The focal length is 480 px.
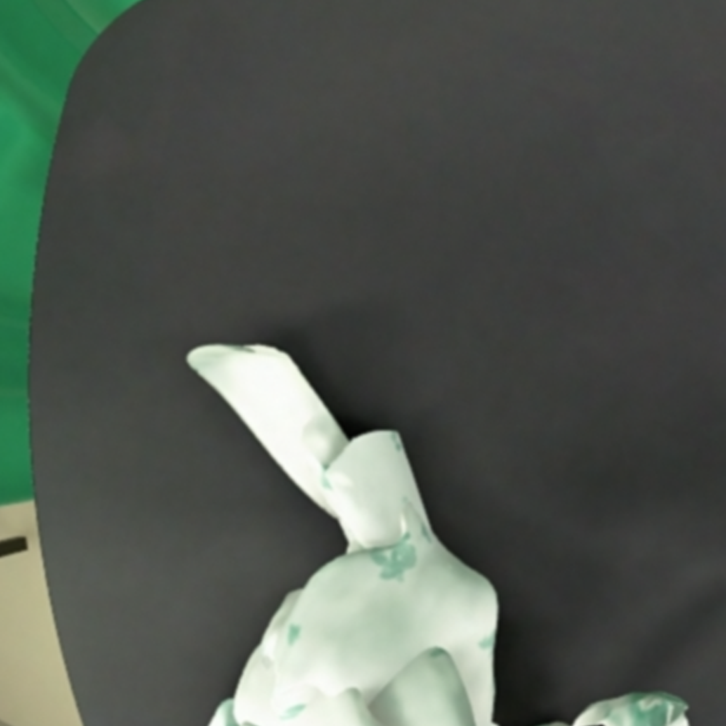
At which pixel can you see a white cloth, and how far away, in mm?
(415,631), 100 mm

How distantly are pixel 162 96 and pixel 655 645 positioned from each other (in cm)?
27.8

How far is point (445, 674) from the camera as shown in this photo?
0.295 ft

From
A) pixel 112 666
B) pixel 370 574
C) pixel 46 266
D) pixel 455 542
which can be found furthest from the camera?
pixel 46 266

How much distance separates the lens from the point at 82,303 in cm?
17.1

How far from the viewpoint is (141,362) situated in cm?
16.1

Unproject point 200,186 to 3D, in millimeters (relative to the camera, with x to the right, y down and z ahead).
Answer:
(-59, -66, 165)

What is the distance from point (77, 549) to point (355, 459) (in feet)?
0.43

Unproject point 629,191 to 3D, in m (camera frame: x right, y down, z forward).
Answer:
(0.083, -0.057, 0.132)

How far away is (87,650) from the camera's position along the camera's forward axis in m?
0.16

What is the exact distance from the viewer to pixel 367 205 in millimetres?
149

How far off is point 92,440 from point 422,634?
0.453 ft

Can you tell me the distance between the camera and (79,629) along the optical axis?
0.516 ft

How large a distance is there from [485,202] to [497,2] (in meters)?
0.10

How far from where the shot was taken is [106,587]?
15.6cm

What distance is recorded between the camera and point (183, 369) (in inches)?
6.18

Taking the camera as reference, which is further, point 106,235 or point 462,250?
point 106,235

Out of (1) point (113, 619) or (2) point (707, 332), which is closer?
(2) point (707, 332)
